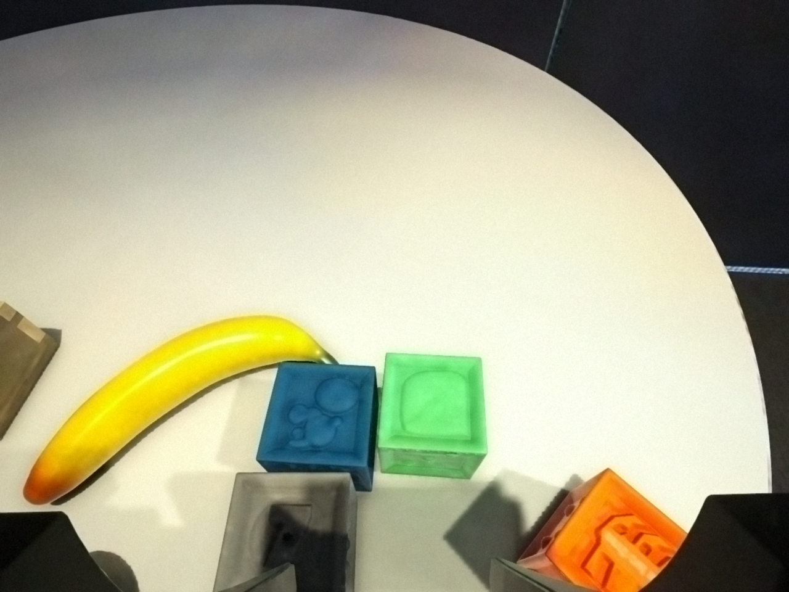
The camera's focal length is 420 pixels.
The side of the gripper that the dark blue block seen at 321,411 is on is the left.
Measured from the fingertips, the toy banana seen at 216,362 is one hundred seventy-two millimetres away.
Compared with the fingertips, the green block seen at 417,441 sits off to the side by thirteen millimetres to the right.
